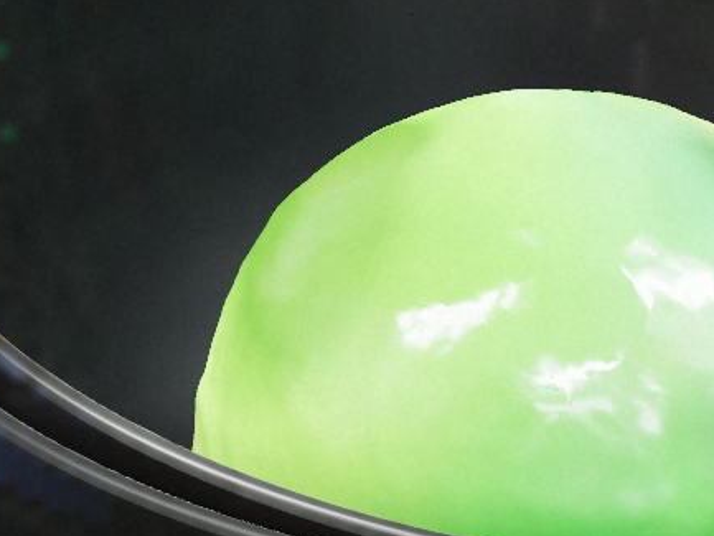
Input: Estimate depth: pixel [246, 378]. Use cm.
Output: 32.8
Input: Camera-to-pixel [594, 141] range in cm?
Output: 32.8
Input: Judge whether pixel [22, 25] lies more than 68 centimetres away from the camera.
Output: no
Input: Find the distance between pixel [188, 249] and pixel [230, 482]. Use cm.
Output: 12.9
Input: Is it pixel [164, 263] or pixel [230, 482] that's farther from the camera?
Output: pixel [164, 263]
